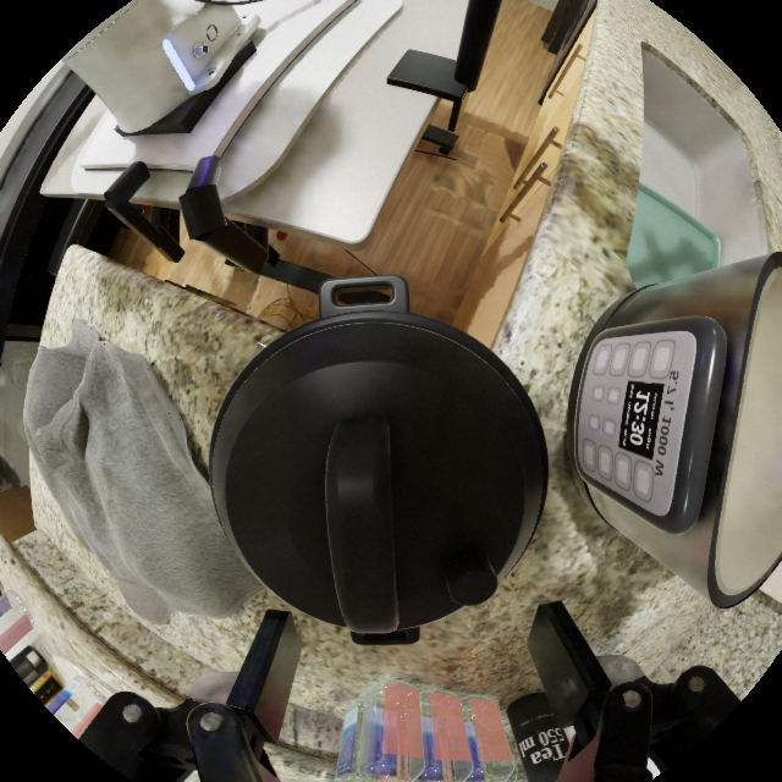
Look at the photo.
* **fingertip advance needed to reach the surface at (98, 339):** 0.151 meters
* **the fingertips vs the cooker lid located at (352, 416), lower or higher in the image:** lower
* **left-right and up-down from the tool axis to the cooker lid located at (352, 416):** 0.029 meters left, 0.048 meters up
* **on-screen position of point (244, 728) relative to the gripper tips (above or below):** below
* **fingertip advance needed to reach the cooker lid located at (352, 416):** 0.098 meters
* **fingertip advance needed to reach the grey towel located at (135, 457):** 0.141 meters
